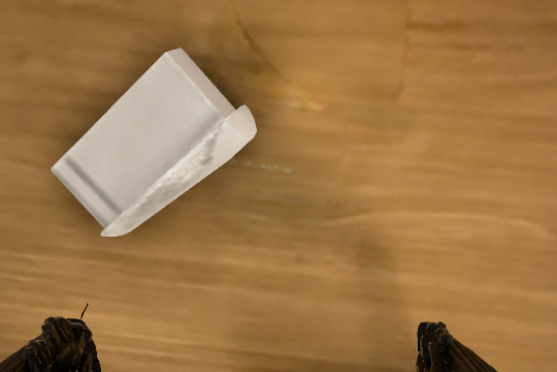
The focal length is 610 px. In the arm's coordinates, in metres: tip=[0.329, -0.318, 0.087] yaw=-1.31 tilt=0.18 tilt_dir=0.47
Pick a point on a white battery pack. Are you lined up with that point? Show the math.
White battery pack: at (158, 125)
Spot straight below the gripper: (269, 174)
Gap right in the image ≈ -0.030 m
Gap up in the image ≈ 0.018 m
Image right, in the arm's axes = (cos(yaw), sin(yaw)) = (cos(-1.31), sin(-1.31)) = (0.258, -0.966)
Image up, in the arm's axes = (-sin(yaw), cos(yaw)) = (0.966, 0.258)
Move = gap right × image right + gap up × image up = -0.030 × (0.258, -0.966) + 0.018 × (0.966, 0.258) = (0.010, 0.034) m
New position = tip + move = (0.329, -0.318) + (0.010, 0.034) = (0.339, -0.284) m
Distance to move = √(0.010² + 0.034²) = 0.035 m
Lined up (within 0.02 m)? 0.035 ≥ 0.02, so no
